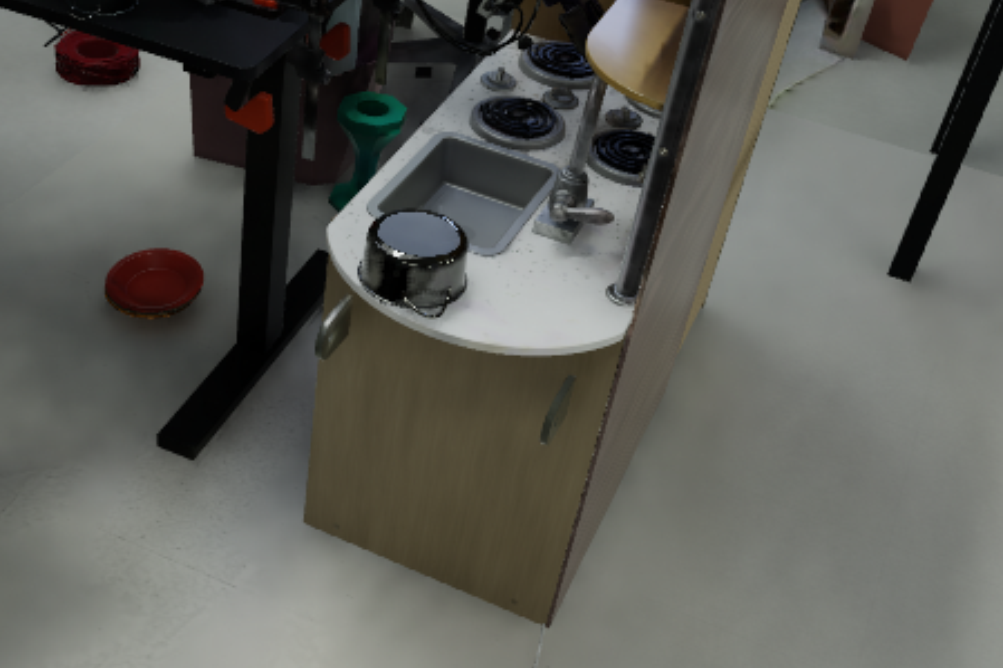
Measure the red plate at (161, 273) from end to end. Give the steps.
True size ≈ 17.6 cm
Opposite edges: (104, 280), (202, 280)
Size in pixels = 202 − 104 = 98 px
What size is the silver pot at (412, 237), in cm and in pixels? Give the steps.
True size ≈ 12.4 cm
Opposite edges: (365, 243), (466, 277)
Size in pixels = √((466 − 365)² + (277 − 243)²) = 107 px
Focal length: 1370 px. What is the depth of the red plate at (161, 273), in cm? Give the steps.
Depth = focal length × true size / size in pixels = 1370 × 17.6 / 98 = 246.0 cm
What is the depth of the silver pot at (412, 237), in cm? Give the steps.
Depth = focal length × true size / size in pixels = 1370 × 12.4 / 107 = 158.8 cm
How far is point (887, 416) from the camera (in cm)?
237.6
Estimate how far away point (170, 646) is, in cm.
188.4
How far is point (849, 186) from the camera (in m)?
2.970
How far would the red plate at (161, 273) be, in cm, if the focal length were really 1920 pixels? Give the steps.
Depth = focal length × true size / size in pixels = 1920 × 17.6 / 98 = 344.8 cm
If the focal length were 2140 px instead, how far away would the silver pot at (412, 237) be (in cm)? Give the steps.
Depth = focal length × true size / size in pixels = 2140 × 12.4 / 107 = 248.0 cm
